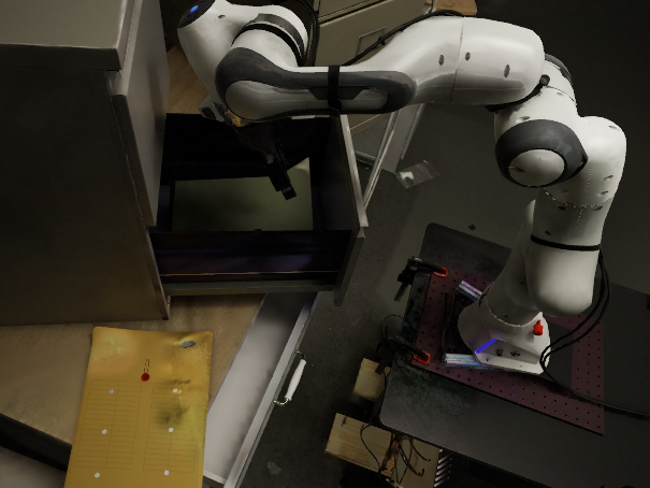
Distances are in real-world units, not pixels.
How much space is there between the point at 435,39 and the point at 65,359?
3.021 feet

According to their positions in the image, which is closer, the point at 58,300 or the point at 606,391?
the point at 58,300

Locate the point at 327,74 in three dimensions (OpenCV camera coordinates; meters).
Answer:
(0.003, -0.212, 0.633)

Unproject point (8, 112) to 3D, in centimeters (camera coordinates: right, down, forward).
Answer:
(-38.6, -16.0, 61.4)

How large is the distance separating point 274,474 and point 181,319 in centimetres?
93.4

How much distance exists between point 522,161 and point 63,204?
662mm

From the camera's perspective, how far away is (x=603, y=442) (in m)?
1.15

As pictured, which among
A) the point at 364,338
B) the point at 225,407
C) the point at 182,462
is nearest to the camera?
the point at 182,462

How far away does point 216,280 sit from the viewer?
1.06m

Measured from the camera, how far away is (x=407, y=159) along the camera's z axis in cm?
276.1

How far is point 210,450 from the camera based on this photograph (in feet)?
3.62

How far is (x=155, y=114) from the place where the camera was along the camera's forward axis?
33.01 inches

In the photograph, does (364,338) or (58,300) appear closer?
(58,300)

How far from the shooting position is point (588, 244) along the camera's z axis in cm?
83.8

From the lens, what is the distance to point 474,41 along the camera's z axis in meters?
0.63

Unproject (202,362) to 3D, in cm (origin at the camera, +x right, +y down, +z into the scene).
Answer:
(-25.5, 24.7, 105.0)

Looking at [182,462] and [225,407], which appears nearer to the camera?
[182,462]

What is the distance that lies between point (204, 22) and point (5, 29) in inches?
9.40

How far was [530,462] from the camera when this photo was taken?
1.10 m

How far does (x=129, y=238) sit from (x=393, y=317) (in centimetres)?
152.2

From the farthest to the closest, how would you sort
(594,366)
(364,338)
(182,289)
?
(364,338)
(594,366)
(182,289)

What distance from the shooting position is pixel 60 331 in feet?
3.48

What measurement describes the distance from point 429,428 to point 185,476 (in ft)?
1.70
